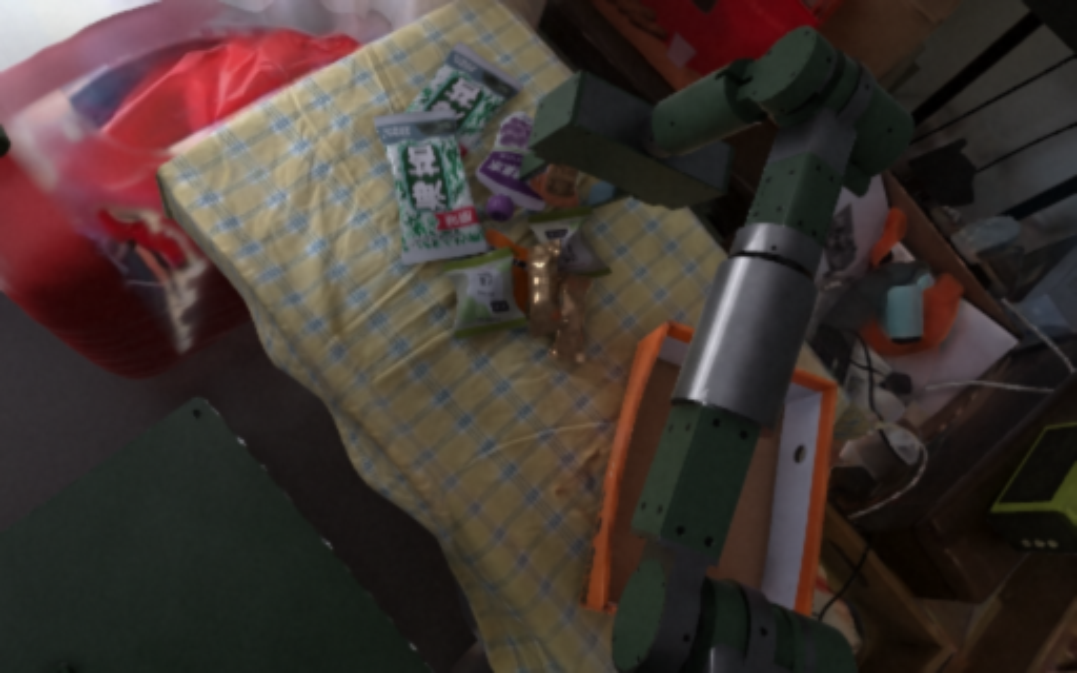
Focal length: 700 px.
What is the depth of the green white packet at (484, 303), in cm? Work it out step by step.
True span: about 7.4 cm
Opposite edges: (475, 257), (491, 332)
Span in pixels = sqrt((491 - 475)^2 + (332 - 257)^2) = 77 px
Distance = focal length * true span / span in pixels = 700 * 7.4 / 77 = 67.3 cm
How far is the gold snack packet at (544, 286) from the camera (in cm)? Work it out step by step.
True span: about 8.7 cm
Opposite edges: (541, 244), (548, 333)
Span in pixels = sqrt((548 - 541)^2 + (333 - 244)^2) = 89 px
Distance = focal length * true span / span in pixels = 700 * 8.7 / 89 = 68.4 cm
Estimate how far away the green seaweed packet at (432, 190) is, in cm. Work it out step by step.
True span: about 14.9 cm
Opposite edges: (416, 111), (446, 258)
Span in pixels = sqrt((446 - 416)^2 + (258 - 111)^2) = 150 px
Distance = focal length * true span / span in pixels = 700 * 14.9 / 150 = 69.5 cm
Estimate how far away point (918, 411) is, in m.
1.050
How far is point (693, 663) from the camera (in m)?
0.351
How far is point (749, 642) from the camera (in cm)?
34.4
